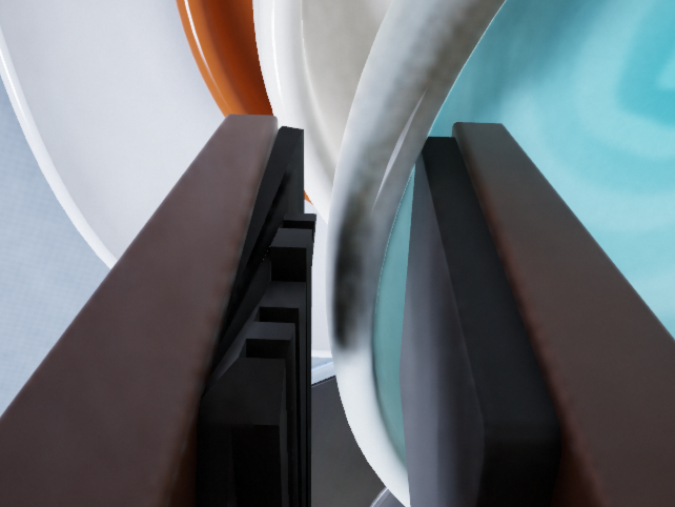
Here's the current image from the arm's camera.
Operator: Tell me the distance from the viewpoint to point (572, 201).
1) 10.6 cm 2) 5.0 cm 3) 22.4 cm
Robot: 1
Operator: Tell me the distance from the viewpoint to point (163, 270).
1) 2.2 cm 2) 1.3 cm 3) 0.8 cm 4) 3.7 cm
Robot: 4
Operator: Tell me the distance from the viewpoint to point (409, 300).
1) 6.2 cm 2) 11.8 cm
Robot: 1
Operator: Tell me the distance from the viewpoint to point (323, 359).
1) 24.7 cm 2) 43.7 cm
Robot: 1
